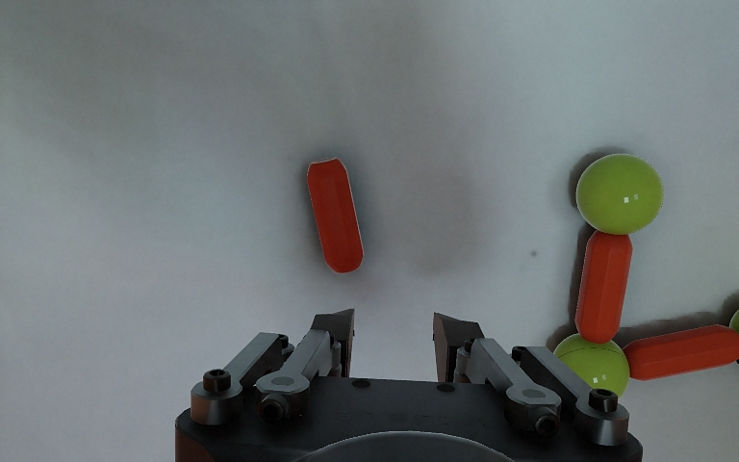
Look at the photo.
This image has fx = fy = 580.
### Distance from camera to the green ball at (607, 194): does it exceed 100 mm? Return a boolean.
true

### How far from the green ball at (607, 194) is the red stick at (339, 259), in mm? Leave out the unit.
115

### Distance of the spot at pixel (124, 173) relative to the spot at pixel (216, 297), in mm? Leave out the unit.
71

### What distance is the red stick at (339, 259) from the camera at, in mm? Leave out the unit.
257

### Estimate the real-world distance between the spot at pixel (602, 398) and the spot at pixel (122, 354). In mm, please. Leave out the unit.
244

